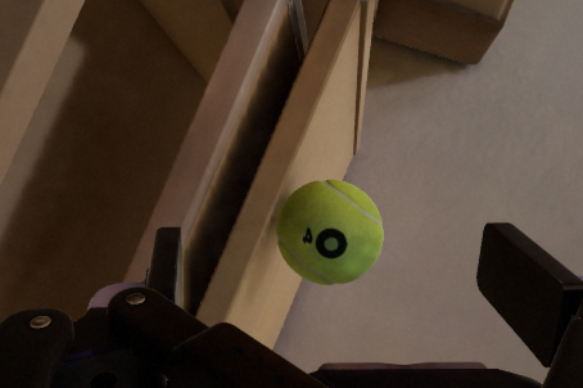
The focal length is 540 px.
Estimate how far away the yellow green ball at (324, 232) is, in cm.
32.3
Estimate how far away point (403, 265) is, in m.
0.815
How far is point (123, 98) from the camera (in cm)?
48.2
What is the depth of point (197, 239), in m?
0.365
